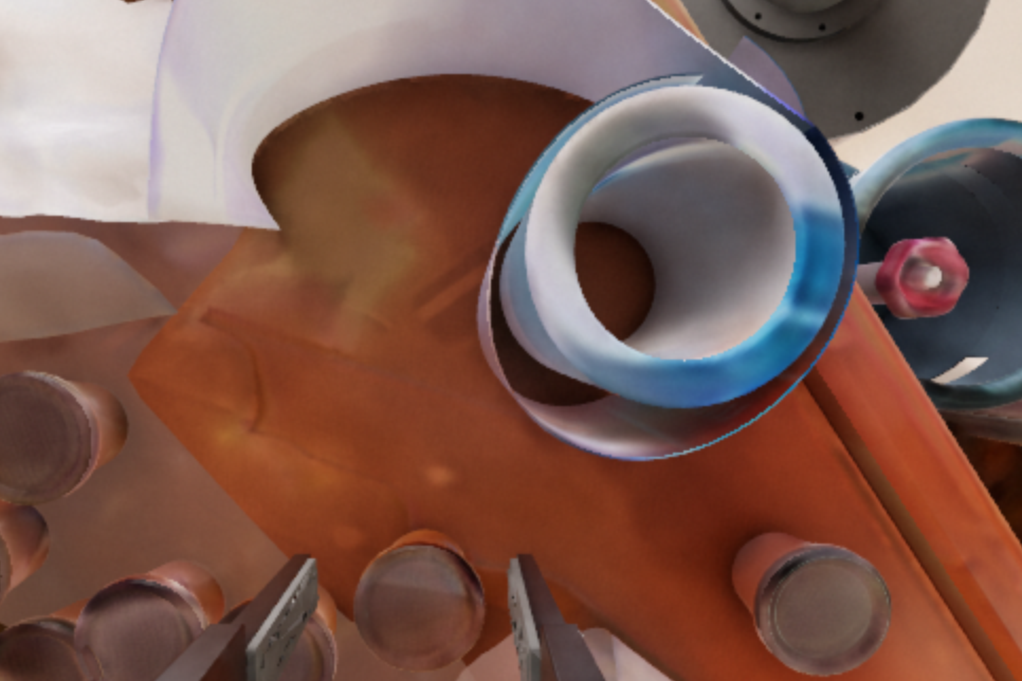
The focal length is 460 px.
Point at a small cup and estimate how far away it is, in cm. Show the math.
Pixel: (445, 597)
Edge pixels: (379, 554), (460, 658)
Span in the image = √((460 - 379)² + (658 - 554)²) = 132 px
Physical span ≈ 4.1 cm
Depth = focal length · physical span / span in the image = 460 · 4.1 / 132 = 14.3 cm
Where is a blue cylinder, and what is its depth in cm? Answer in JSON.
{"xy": [690, 153], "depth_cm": 9.9}
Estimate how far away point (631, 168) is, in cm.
10.6
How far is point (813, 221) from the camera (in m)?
0.091
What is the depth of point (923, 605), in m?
0.168
